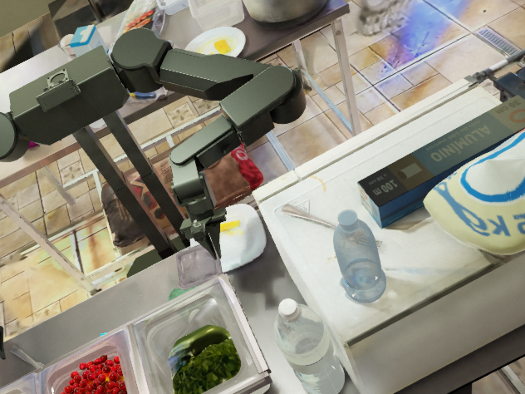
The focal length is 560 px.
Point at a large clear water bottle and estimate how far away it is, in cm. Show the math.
Position in the image: (321, 362)
Endpoints: (288, 363), (331, 341)
Size in pixels = sqrt((331 - 288)^2 + (363 - 341)^2) = 48 px
True size ≈ 9.0 cm
Depth = focal length * true size / size in pixels = 560 * 9.0 / 48 = 105.0 cm
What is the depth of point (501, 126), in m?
0.974
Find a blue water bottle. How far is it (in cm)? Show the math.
Position in the image: (362, 268)
Endpoints: (339, 266), (379, 257)
Size in pixels = sqrt((379 - 339)^2 + (266 - 257)^2) = 41 px
True size ≈ 6.1 cm
Depth = focal length * true size / size in pixels = 560 * 6.1 / 41 = 83.3 cm
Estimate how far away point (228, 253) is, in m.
1.450
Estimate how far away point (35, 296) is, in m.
2.847
